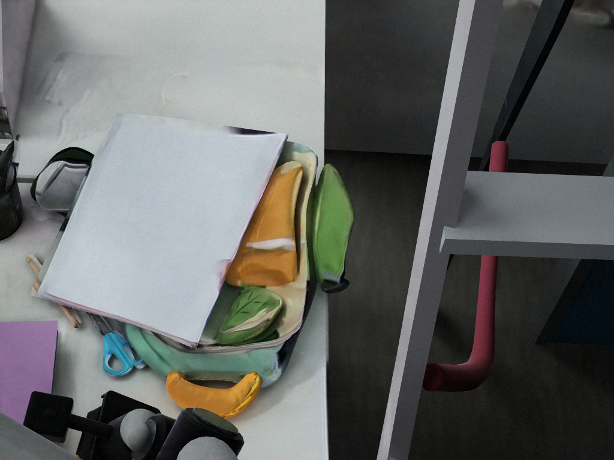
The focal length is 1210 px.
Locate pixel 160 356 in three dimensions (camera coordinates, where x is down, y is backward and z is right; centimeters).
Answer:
(14.8, -141.3, -17.1)

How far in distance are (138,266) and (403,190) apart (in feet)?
3.533

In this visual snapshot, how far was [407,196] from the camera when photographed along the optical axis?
7.987 feet

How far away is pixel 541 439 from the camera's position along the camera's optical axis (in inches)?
85.95

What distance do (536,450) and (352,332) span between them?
397 millimetres

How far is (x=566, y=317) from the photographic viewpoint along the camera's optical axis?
2.197 metres

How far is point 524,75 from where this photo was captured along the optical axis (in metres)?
1.554

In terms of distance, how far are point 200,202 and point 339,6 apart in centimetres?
74.8

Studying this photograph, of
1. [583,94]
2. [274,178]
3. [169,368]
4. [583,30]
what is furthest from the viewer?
[583,94]

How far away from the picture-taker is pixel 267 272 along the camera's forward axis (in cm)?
147.2

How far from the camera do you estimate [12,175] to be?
1467mm

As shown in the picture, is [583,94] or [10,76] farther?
[583,94]

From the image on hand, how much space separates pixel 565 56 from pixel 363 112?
40.3 cm

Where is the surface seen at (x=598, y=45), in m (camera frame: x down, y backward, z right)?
(-0.334, -2.194, 0.527)

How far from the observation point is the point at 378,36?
2.178m

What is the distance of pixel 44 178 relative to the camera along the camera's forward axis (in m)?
1.519

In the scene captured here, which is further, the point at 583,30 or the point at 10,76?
the point at 583,30
